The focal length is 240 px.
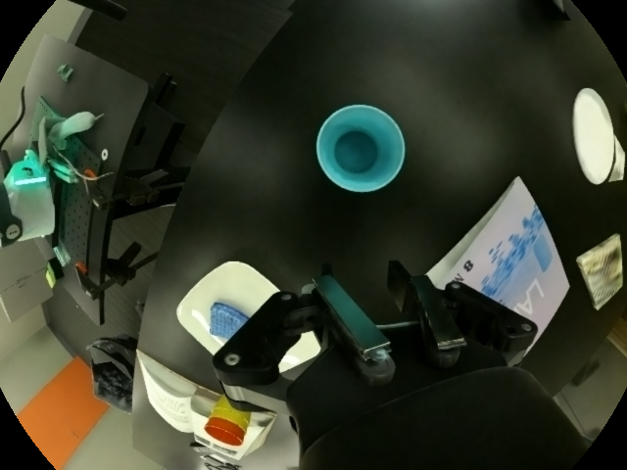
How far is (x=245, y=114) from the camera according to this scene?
0.273 m

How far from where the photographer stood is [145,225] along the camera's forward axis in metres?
1.175

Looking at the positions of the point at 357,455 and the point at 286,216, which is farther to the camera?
the point at 286,216

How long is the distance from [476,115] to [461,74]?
58 mm

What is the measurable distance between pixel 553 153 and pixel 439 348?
41.0 centimetres

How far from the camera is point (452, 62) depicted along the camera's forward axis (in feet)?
0.723

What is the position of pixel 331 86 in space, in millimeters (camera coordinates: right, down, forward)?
(22, -180, 253)

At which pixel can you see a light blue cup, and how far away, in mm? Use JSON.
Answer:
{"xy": [370, 136], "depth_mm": 259}

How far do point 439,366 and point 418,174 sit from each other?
25.5 cm

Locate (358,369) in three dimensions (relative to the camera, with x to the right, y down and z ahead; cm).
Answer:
(1.4, 4.3, 6.7)

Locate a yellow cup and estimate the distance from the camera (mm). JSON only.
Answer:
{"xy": [234, 418], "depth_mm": 326}

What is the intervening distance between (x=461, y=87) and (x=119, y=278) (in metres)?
0.709

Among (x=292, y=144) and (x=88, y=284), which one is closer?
(x=292, y=144)

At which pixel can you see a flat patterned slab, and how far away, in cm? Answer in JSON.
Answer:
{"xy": [583, 265], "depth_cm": 24.7}

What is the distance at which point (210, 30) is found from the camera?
824 millimetres

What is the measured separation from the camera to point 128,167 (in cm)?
88.2

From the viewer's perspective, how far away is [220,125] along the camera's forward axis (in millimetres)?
280

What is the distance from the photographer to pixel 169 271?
0.357m

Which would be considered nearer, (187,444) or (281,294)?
(281,294)

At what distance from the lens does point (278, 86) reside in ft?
0.849
